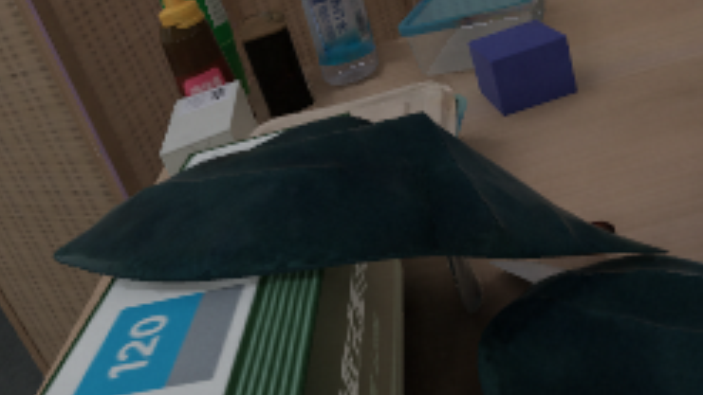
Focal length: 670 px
Operator: For this image, determine the depth of the purple box located at (513, 66). Use cm. Roughly is fine. Digits only.
Robot: 49
Operator: What's the grasp width for the purple box located at (513, 66) in cm? Roughly is fine. Digits only.
Robot: 7
